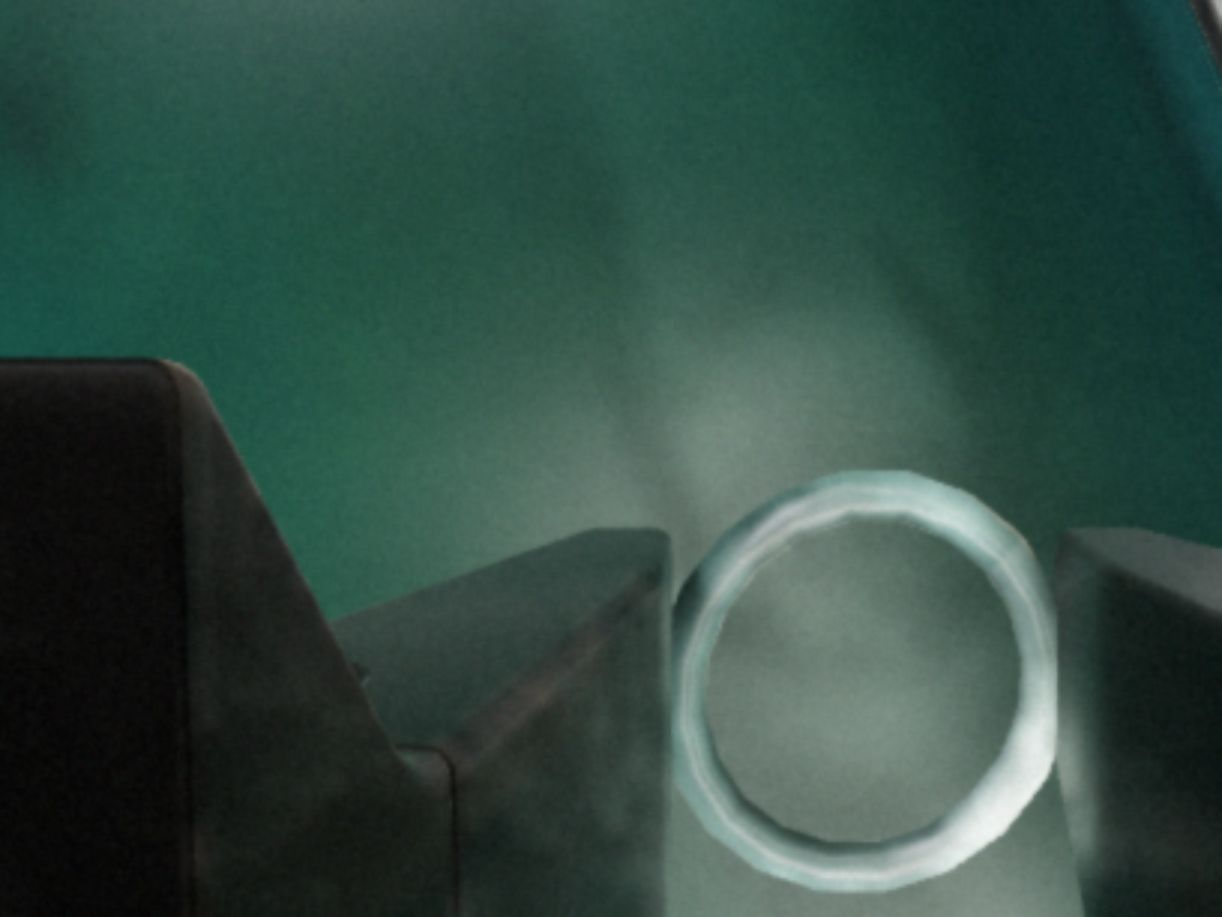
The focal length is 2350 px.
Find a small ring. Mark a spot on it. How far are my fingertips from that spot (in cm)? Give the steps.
Where the fingertips would meet: pixel (836, 647), depth ≈ 11.5 cm
Small ring: pixel (714, 789), depth ≈ 11.3 cm
Forward = object depth - fingertip depth = 11.3 - 11.5 = -0.2 cm
Right of the fingertips ≈ -0.6 cm
Down from the fingertips ≈ 0.6 cm
Distance = sqrt(forward^2 + right^2 + down^2) = sqrt((-0.2)^2 + (-0.6)^2 + 0.6^2) = 0.9 cm
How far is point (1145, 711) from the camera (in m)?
0.094
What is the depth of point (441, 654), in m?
0.078
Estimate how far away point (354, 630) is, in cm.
8.3
